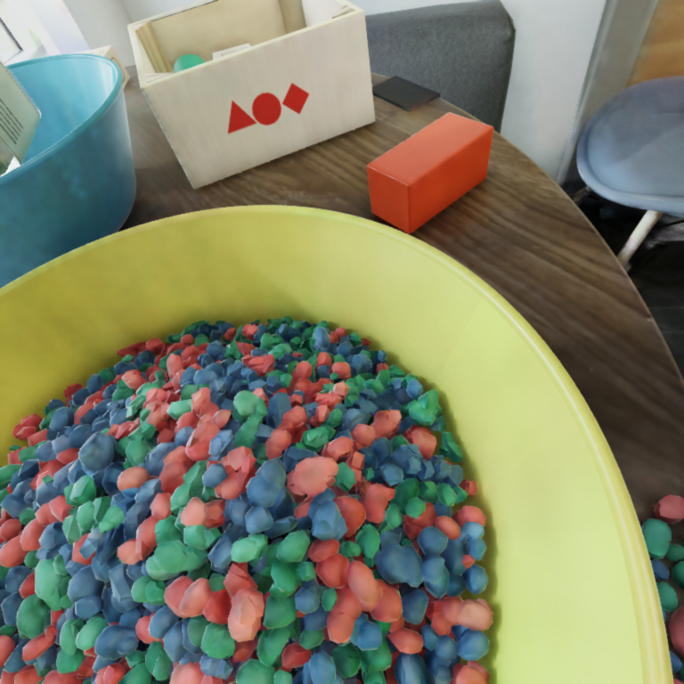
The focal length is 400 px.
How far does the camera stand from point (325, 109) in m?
0.256

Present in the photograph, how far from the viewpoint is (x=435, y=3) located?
128.3cm

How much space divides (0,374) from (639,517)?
0.196m

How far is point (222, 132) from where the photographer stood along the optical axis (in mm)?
243

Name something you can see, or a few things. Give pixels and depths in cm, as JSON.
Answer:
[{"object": "orange-red block", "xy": [442, 146], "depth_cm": 19.4}, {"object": "wooden box", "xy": [252, 102], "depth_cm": 23.8}, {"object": "gravel", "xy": [101, 499], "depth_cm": 8.9}, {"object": "chair", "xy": [631, 166], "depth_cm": 128.2}]

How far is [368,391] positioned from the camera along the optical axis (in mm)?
109

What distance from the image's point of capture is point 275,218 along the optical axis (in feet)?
0.399

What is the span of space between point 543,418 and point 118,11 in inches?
73.28

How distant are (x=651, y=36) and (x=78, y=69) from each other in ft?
5.873

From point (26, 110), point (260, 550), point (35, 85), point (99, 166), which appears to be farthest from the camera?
point (35, 85)

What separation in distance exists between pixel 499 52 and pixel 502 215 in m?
1.222

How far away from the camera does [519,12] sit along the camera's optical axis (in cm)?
128.3

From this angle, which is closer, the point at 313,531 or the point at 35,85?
the point at 313,531

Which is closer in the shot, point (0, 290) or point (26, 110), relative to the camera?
point (0, 290)

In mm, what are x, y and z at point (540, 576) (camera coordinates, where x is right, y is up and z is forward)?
(37, -43, 74)

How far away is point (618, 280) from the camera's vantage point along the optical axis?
0.549 ft

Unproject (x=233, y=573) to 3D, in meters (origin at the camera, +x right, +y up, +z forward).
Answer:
(-0.022, -0.046, 0.080)

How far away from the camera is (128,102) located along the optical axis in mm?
371
